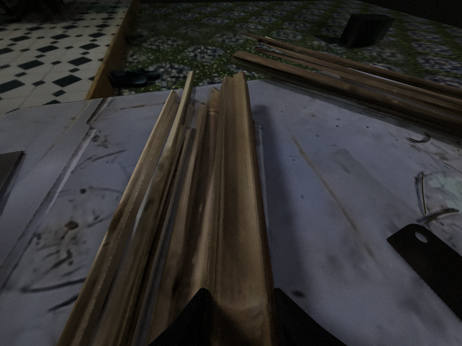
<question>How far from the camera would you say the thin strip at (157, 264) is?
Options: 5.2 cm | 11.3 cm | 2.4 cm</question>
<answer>11.3 cm</answer>
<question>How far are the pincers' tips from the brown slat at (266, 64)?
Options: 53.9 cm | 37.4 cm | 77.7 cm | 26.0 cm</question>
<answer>37.4 cm</answer>
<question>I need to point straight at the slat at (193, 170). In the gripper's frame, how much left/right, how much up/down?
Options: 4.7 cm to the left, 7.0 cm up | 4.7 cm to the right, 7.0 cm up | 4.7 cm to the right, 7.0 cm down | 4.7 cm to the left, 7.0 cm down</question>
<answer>4.7 cm to the left, 7.0 cm up</answer>
